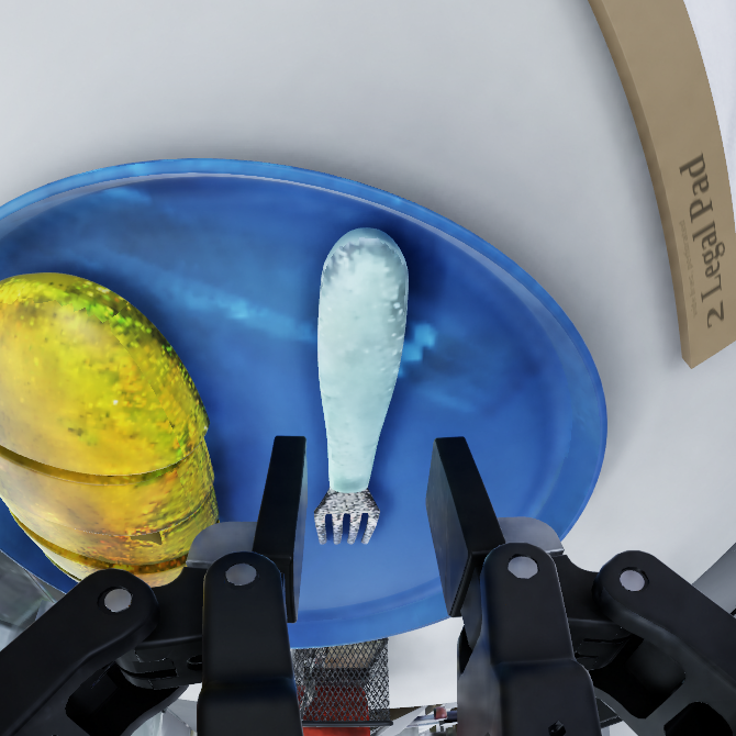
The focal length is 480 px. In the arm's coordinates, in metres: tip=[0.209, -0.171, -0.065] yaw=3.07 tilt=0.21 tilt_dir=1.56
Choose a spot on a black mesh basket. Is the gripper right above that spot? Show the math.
Black mesh basket: pixel (378, 723)
Going straight down, the gripper lands at: (362, 414)
Error right in the picture ~ 0.019 m
Error up in the picture ~ -0.217 m
Picture right, in the arm's axes = (cos(yaw), sin(yaw)) = (cos(3.07), sin(3.07)) = (-0.997, 0.072)
Picture up, in the arm's axes = (-sin(yaw), cos(yaw)) = (-0.072, -0.997)
Move = error right * picture right + error up * picture up = 0.019 * (-0.997, 0.072) + (-0.217) * (-0.072, -0.997) = (-0.003, 0.218) m
New position = tip + move = (0.209, -0.171) + (-0.003, 0.218) = (0.206, 0.047) m
Distance to move = sqrt((-0.003)**2 + 0.218**2) = 0.218 m
Lined up (within 0.02 m)? 0.218 >= 0.02, so no
